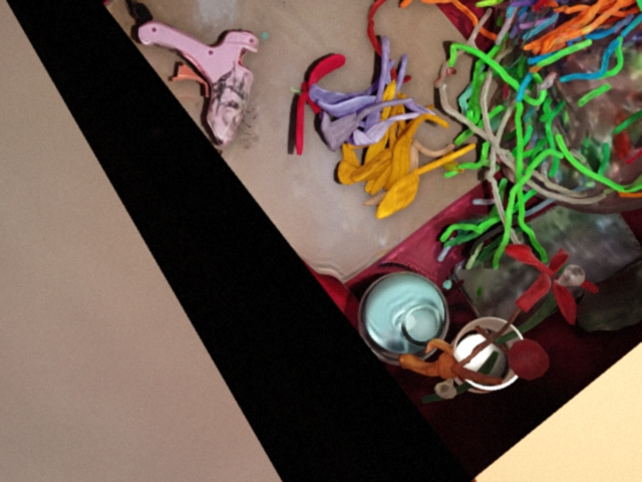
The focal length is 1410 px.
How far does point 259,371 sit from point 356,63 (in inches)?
31.43

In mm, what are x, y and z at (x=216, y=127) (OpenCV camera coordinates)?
(-96, -104, 1296)

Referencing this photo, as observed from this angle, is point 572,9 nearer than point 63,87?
Yes

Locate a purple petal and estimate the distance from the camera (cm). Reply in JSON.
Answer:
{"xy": [359, 138], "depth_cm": 128.3}

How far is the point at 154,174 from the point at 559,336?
23.60 inches

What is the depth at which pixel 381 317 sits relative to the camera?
1198mm

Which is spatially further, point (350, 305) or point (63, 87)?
point (63, 87)

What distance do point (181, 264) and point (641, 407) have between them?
4.536 feet

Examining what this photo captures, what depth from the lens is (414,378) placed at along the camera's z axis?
1.289 metres

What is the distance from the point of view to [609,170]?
1.254 metres

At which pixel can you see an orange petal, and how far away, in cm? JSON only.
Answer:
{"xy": [398, 155], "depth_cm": 129.0}

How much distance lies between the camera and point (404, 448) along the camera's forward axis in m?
0.767

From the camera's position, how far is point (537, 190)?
4.121 ft

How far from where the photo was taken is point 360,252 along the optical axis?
1.303m

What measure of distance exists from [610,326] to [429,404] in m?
0.176

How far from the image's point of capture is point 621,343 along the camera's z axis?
1.287 meters

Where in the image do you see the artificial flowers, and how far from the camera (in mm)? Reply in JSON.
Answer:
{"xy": [532, 365], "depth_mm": 1073}

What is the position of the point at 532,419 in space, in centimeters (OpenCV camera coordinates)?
(19.1, 16.1, 128.1)

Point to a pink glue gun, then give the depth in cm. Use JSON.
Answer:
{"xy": [223, 121], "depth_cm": 129.6}

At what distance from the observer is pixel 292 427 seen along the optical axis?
2.021 meters

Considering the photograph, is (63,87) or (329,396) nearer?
(329,396)
